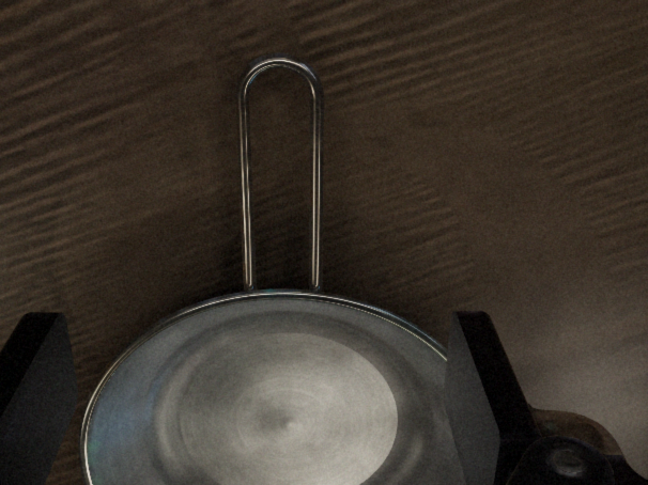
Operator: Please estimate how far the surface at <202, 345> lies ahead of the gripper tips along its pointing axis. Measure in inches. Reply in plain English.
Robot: Along the gripper's pointing direction, the surface at <202, 345> lies ahead of the fingertips by 3.3 inches.
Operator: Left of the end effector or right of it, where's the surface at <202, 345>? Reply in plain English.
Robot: The surface at <202, 345> is positioned to the gripper's left.
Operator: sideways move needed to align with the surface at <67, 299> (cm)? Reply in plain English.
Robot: The left/right displacement of the surface at <67, 299> relative to the tool tip is 6.9 centimetres left.
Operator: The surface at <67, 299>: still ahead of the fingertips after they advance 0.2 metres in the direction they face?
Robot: No.
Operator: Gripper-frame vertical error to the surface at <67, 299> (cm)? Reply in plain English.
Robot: The TCP, moving up or down in gripper coordinates to center on the surface at <67, 299>, needs to go 4.6 centimetres down.
